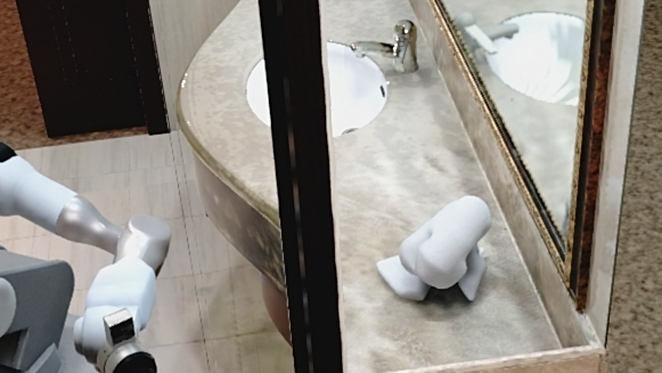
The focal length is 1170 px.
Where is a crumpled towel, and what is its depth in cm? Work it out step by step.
Position in the image: (441, 260)
Edge pixels: (404, 298), (490, 226)
Size in pixels = √((490 - 404)² + (298 - 226)²) = 112 px
True size ≈ 20.2 cm
Distance from the camera = focal length · true size / size in pixels = 1170 · 20.2 / 112 = 211.0 cm
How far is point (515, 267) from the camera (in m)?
2.166
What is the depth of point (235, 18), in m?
3.057
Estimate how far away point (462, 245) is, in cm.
200.2
